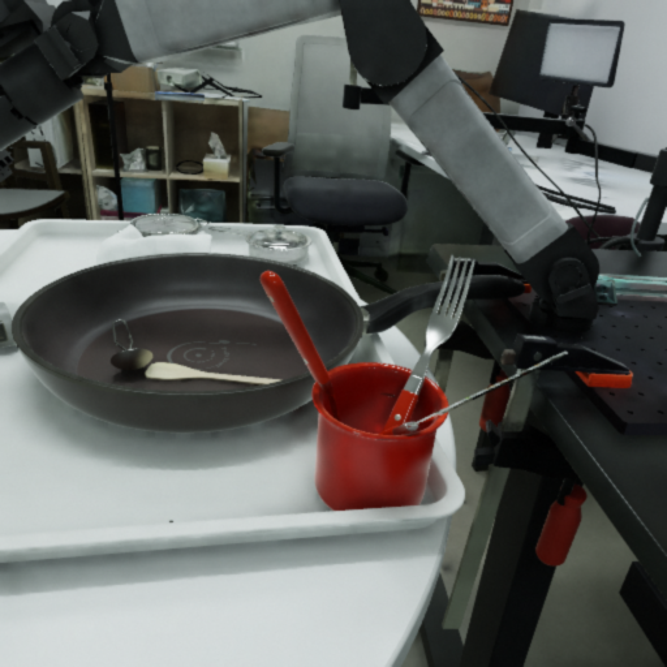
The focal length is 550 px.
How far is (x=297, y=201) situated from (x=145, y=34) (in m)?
1.727

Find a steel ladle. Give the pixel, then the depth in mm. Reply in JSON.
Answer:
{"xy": [125, 362], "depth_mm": 496}

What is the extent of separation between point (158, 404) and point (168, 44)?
0.303 meters

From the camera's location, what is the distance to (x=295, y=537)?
358 mm

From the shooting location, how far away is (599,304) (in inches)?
24.46

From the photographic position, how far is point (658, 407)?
0.438 metres

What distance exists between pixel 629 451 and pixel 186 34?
18.97 inches

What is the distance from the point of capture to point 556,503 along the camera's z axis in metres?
0.539

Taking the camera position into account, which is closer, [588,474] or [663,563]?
[663,563]

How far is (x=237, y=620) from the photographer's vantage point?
30.9cm

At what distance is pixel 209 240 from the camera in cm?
74.6

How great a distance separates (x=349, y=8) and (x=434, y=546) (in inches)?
15.90

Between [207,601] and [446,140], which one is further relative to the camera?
[446,140]

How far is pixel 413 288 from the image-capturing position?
0.584 m

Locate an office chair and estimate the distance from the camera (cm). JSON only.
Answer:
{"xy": [318, 194], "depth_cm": 220.9}

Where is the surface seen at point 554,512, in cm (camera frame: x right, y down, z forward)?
(21.5, 17.5, 53.8)

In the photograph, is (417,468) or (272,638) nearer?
(272,638)

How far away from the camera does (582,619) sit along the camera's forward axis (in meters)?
1.169

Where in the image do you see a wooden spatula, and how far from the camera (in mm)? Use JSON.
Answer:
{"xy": [159, 369], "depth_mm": 517}

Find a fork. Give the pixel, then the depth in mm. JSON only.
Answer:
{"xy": [446, 326], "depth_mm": 403}

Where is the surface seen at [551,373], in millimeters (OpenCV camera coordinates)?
(197, 36, 498)
